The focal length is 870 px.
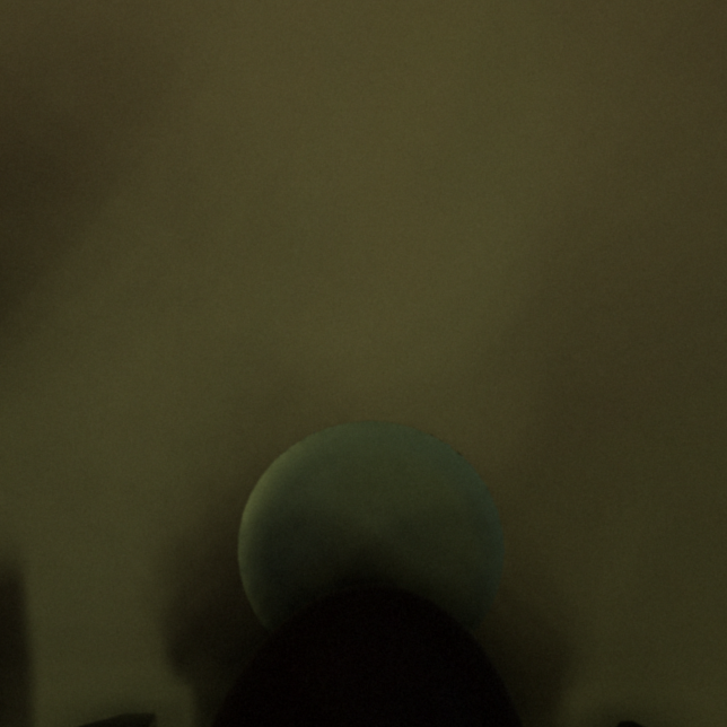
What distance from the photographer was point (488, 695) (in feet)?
0.287

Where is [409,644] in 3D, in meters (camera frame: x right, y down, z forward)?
(0.005, 0.028, 0.086)

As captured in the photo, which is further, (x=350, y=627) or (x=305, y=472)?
(x=305, y=472)

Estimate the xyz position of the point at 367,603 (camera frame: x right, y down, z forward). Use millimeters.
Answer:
(0, 25, 91)

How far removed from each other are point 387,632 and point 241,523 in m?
0.032

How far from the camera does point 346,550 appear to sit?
112 mm

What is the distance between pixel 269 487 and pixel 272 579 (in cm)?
1.2

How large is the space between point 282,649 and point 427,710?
1.6 cm

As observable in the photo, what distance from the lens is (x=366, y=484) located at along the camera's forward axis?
0.111 metres

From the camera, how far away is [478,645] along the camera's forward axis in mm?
93

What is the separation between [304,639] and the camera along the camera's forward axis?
0.291ft

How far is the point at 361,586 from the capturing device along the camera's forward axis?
0.095 meters

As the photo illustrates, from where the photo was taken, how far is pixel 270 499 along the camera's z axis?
0.112 metres

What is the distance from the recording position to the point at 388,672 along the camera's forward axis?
84mm

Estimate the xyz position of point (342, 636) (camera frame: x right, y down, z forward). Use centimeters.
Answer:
(-0.2, 2.7, 8.7)

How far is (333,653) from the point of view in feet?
0.281

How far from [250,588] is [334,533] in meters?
0.013
